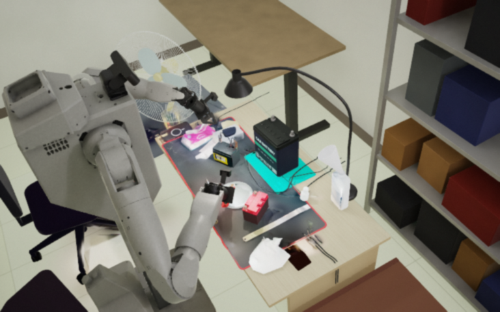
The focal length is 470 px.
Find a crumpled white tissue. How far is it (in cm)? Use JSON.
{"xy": [271, 256], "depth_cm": 188.0}
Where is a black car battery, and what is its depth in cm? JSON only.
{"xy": [284, 156], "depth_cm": 212.9}
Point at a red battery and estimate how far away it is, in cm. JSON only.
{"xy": [260, 208], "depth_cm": 198.2}
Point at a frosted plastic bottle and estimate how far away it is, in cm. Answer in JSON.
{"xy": [338, 186], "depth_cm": 195.2}
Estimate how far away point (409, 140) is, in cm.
242.9
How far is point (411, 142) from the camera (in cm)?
242.2
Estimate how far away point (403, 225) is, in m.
2.766
